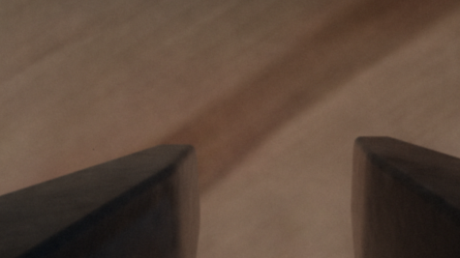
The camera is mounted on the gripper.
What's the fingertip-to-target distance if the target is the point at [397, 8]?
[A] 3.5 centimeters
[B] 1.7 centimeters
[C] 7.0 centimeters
[C]

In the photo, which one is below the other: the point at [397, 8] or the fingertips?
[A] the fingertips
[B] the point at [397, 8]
[A]

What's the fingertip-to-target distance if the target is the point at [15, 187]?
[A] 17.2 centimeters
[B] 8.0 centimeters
[B]

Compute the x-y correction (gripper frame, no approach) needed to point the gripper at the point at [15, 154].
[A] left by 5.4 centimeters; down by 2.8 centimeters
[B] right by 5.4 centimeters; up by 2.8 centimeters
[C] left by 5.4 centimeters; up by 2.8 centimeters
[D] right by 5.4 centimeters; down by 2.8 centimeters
[A]

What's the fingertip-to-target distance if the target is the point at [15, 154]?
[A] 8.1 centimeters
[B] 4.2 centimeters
[A]

